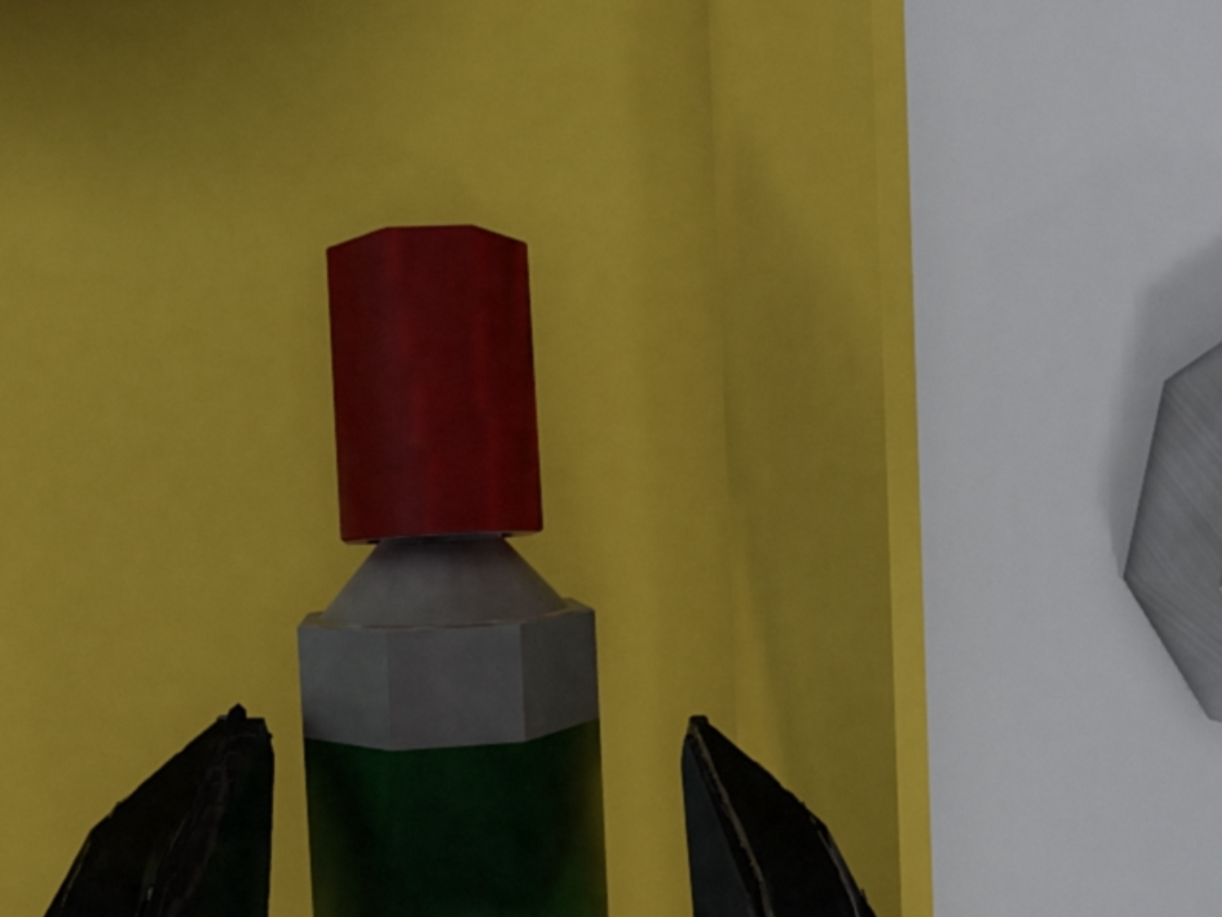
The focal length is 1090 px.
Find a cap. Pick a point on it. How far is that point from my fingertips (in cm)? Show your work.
Where the fingertips would meet: pixel (470, 727), depth ≈ 11.6 cm
Cap: pixel (431, 473), depth ≈ 11.2 cm
Forward = object depth − fingertip depth = 11.2 − 11.6 = -0.4 cm
Right of the fingertips ≈ -0.4 cm
Down from the fingertips ≈ -2.7 cm
Straight-line distance = √(forward² + right² + down²) = √((-0.4)² + (-0.4)² + (-2.7)²) = 2.8 cm
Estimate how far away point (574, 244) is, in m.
0.140
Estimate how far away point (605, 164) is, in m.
0.140
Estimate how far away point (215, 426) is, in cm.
13.7
